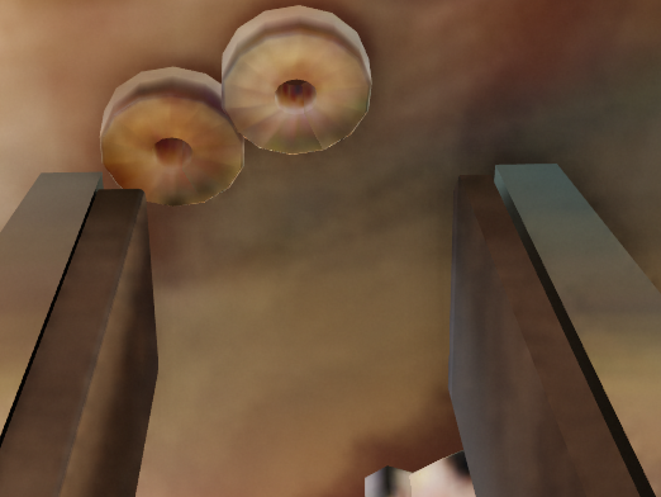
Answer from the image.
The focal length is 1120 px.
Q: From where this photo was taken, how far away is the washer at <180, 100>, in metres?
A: The camera is 0.070 m from the washer at <180, 100>.
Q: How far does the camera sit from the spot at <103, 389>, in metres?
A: It's roughly 0.055 m from the lens.
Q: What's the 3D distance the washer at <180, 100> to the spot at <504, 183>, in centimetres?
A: Approximately 2.1 cm.
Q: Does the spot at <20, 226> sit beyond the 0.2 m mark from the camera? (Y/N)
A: N.
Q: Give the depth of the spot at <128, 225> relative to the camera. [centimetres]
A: The camera is 6.7 cm from the spot at <128, 225>.
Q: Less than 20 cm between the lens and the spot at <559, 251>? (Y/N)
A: Y.
